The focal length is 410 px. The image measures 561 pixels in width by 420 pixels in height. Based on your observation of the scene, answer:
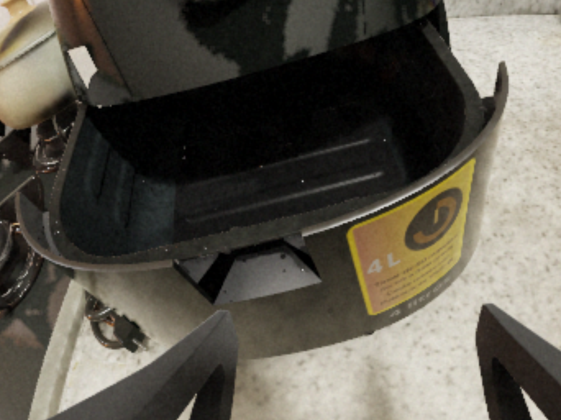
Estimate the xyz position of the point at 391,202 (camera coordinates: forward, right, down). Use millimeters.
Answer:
(127, 36, -2)

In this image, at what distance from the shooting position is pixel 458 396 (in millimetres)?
194

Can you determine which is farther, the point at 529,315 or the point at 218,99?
the point at 218,99

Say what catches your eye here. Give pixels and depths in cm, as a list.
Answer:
- glass lid [40,22]: 35.3 cm
- cream cooking pot [25,91]: 36.7 cm

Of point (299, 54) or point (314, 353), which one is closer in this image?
point (299, 54)

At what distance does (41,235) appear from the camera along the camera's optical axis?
0.608 feet

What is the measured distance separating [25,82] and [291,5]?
1.112 feet

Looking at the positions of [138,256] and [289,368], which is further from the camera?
[289,368]

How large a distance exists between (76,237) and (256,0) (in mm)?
148

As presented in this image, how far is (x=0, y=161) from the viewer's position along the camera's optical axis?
0.53 m

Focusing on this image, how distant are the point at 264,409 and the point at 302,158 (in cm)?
17.1

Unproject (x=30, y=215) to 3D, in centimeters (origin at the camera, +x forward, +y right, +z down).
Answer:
(18.5, -13.1, 0.6)

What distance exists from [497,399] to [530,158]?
10.30 inches

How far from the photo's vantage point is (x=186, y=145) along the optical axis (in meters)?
0.33

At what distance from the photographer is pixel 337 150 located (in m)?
0.28

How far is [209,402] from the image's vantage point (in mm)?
95

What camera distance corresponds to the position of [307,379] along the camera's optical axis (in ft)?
0.75

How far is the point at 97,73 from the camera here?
0.19 m
